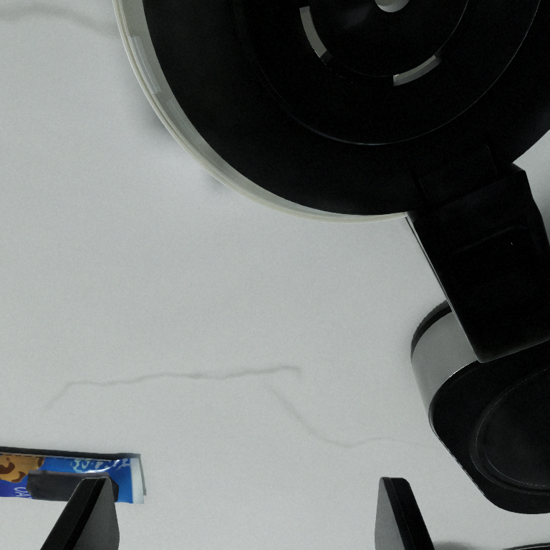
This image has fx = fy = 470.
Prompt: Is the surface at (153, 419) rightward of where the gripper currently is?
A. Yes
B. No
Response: B

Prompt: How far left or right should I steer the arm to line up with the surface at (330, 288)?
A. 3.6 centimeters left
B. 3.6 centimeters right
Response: B

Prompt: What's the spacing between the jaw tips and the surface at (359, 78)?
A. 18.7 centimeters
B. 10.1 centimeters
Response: B

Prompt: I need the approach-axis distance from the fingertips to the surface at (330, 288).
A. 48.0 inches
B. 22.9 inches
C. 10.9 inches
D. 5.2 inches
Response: D

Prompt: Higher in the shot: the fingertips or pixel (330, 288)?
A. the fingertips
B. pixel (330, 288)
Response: B

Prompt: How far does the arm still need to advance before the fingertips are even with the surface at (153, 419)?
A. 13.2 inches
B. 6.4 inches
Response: B

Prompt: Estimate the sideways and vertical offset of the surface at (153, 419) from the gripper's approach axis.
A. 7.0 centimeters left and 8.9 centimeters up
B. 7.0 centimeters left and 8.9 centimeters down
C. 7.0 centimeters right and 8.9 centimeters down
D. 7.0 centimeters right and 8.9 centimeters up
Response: B

